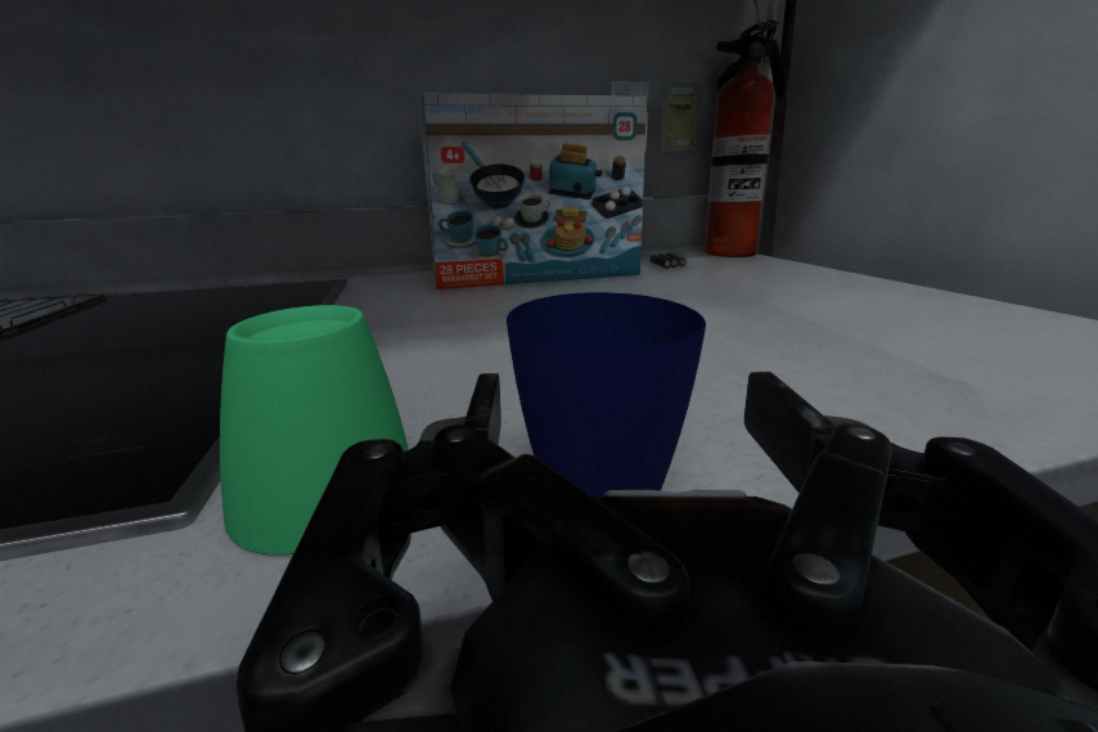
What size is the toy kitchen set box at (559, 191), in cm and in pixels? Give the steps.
True size ≈ 28.5 cm
Edge pixels: (427, 191), (642, 191)
Size in the image = 642 - 427 = 215 px
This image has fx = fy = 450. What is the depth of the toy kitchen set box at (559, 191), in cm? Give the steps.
Distance from the camera = focal length × true size / size in the image = 450 × 28.5 / 215 = 59.7 cm
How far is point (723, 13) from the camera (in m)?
0.77
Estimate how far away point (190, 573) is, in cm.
16.3
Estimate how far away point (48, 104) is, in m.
0.58
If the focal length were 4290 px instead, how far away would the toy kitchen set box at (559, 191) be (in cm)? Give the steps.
Distance from the camera = focal length × true size / size in the image = 4290 × 28.5 / 215 = 568.7 cm
